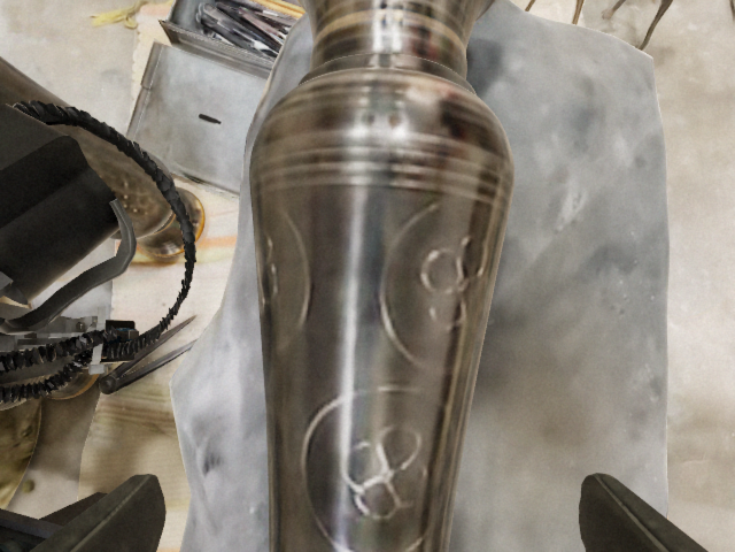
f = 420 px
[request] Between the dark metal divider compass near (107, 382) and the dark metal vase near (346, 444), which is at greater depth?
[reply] The dark metal divider compass, I'd say.
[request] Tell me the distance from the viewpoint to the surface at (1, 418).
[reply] 44 cm or so.
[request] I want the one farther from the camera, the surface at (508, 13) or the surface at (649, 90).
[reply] The farther one is the surface at (649, 90).
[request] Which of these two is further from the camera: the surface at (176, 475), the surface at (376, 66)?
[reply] The more distant is the surface at (176, 475).
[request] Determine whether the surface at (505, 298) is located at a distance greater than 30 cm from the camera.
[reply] no
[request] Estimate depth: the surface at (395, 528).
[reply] Estimated at 12 cm.
